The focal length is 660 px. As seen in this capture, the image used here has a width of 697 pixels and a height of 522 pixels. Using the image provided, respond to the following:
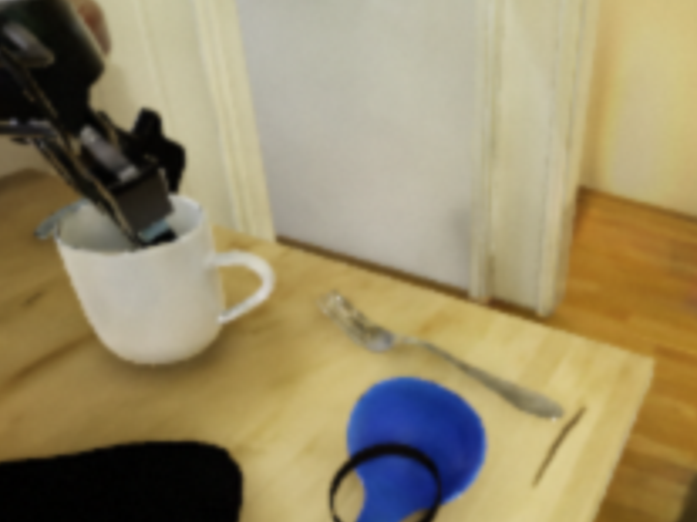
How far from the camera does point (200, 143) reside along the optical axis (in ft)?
3.528

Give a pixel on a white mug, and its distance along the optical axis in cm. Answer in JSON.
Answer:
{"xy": [159, 318], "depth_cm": 51.1}

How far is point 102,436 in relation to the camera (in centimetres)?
49.3

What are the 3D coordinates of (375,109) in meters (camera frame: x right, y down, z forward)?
(0.119, -0.440, 2.063)

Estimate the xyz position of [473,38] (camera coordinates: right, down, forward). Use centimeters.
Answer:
(34.5, -58.3, 176.3)

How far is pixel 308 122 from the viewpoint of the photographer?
88.23 inches

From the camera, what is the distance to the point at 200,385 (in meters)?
0.523

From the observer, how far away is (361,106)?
6.845ft

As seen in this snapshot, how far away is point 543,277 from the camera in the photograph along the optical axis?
1957mm

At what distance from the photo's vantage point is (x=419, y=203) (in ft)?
6.991

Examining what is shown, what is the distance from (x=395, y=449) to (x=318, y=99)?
6.113 ft

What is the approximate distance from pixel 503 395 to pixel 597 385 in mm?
74

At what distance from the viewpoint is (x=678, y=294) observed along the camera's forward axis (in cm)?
204.9

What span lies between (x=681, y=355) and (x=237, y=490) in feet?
5.656
